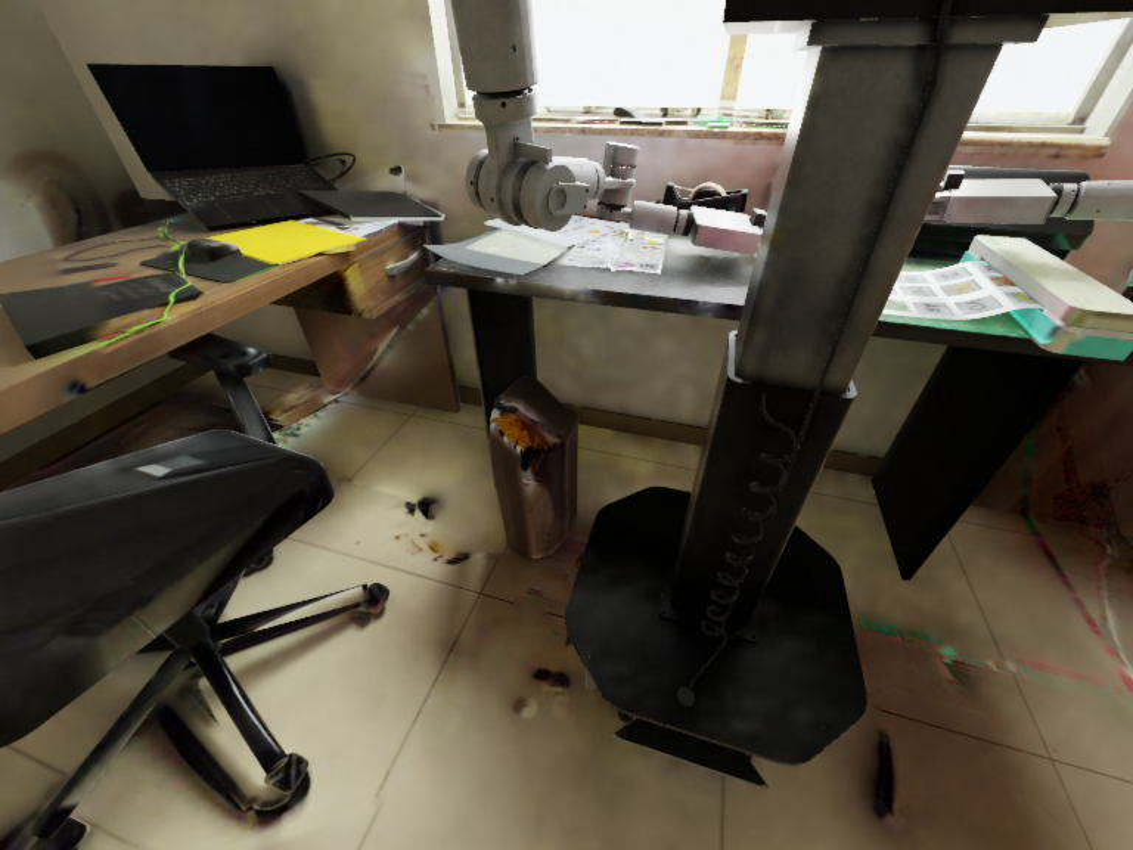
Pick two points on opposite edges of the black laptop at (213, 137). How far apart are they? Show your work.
Real size ≈ 43.6 cm
Opposite edges: (147, 172), (285, 100)
Size in the image = sqrt((285 - 147)^2 + (172 - 100)^2) = 156 px
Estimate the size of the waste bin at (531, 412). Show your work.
Real size ≈ 49.4 cm
Opposite edges: (530, 557), (536, 379)
Size in the image = sqrt((536 - 530)^2 + (557 - 379)^2) = 178 px
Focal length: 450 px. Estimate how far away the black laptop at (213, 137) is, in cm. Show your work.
Depth = focal length * real size / size in the image = 450 * 43.6 / 156 = 125.8 cm
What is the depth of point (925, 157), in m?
0.376
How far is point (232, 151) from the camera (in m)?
1.336
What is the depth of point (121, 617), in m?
0.594
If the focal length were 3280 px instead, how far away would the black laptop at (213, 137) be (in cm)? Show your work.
Depth = focal length * real size / size in the image = 3280 * 43.6 / 156 = 916.7 cm
